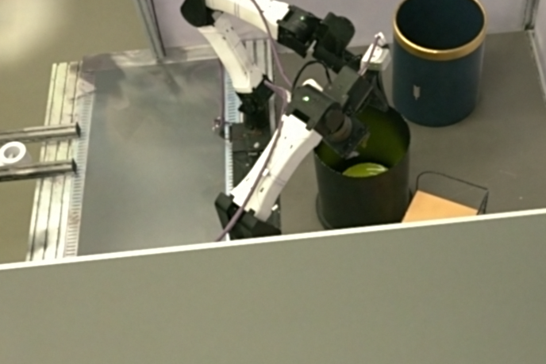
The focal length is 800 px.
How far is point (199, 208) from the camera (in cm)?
196.6
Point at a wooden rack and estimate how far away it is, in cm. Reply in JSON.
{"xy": [433, 211], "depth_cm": 172.8}
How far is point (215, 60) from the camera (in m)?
2.22
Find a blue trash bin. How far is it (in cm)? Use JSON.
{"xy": [440, 48], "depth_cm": 213.2}
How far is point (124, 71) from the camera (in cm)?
221.2
